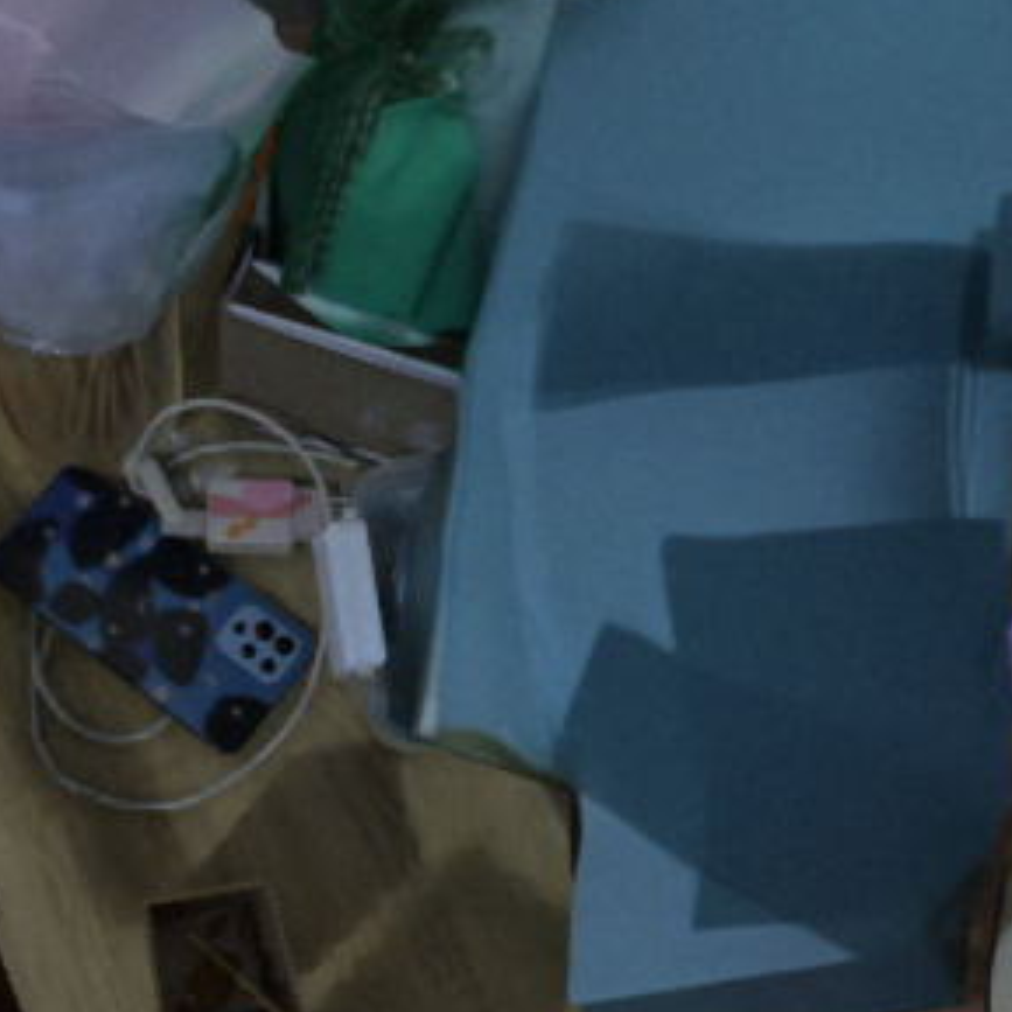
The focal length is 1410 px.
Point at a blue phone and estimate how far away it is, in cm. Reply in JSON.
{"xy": [110, 597], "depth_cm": 75.0}
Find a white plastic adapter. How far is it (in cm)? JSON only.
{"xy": [362, 639], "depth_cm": 64.1}
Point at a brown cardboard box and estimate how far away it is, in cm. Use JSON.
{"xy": [250, 933], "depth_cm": 72.8}
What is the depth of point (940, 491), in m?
0.669
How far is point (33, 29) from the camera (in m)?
0.426
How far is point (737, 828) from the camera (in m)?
0.644
